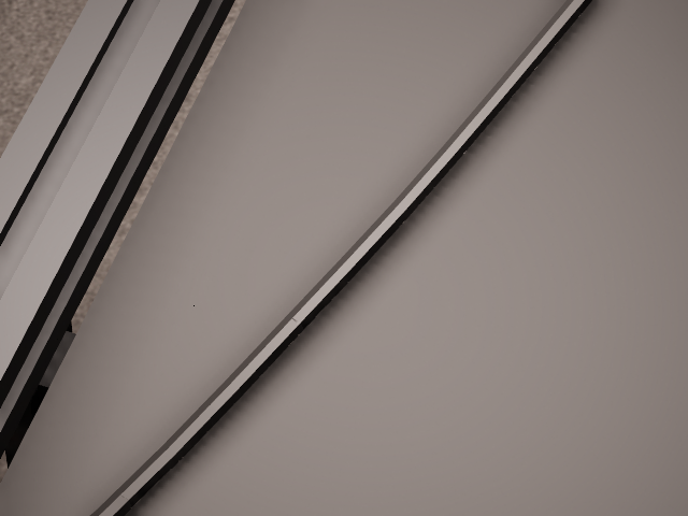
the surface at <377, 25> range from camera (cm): 79.7
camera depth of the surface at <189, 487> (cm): 70.0
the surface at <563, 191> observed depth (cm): 76.3
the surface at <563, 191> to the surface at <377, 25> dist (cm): 8.1
